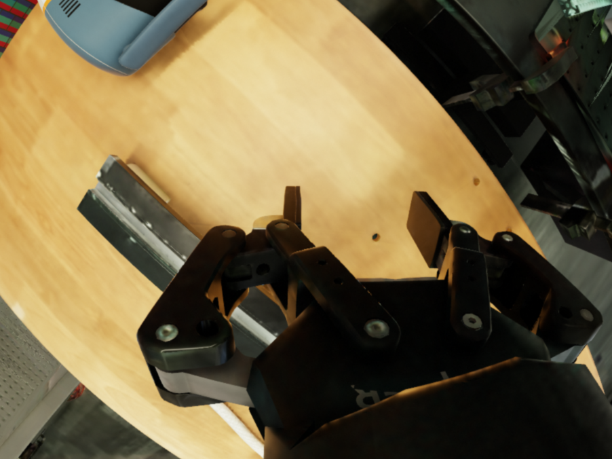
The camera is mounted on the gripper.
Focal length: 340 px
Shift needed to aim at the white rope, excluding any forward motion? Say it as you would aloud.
Left by ninety-six millimetres and down by three hundred fifty-three millimetres.

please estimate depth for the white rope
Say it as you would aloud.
Three hundred seventy-eight millimetres.

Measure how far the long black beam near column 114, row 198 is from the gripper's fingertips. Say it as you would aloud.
Two hundred thirty-six millimetres.

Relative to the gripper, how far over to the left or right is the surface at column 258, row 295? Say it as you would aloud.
Left by fifty-nine millimetres.

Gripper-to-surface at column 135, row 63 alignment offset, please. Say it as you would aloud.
Left by one hundred sixty-nine millimetres and up by seventy-one millimetres.

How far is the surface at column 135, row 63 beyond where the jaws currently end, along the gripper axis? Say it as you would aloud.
One hundred thirty-four millimetres.

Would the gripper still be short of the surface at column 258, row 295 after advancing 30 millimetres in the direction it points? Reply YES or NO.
YES.

